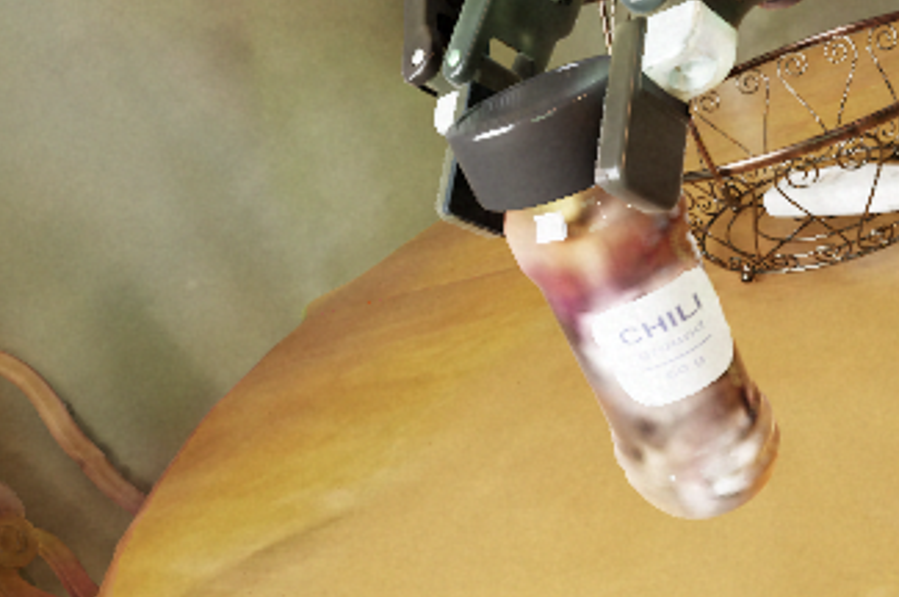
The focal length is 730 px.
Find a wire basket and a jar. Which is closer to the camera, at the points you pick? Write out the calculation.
Wire basket: pixel (892, 111), depth ≈ 42.6 cm
Jar: pixel (656, 355), depth ≈ 17.5 cm
Compare the depths: 17.5 < 42.6
Closer to the camera: jar
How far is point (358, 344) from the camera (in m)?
0.840
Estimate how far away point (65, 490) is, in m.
1.222
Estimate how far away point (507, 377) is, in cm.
60.3
